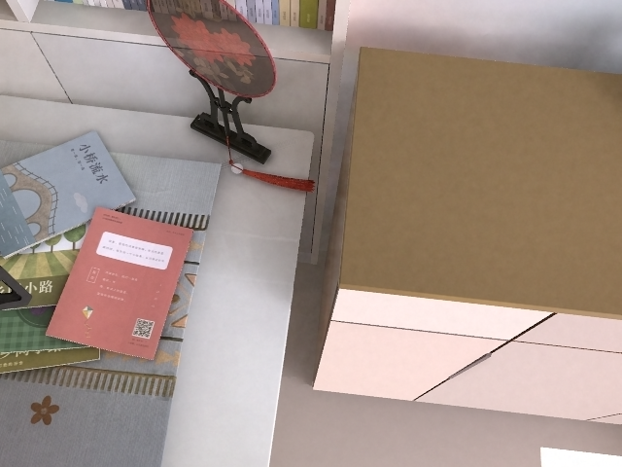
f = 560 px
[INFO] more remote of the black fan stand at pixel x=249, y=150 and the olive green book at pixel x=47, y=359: the black fan stand
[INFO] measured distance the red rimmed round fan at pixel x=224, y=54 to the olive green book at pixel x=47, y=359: 0.532 metres
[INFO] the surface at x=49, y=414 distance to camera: 0.833 metres
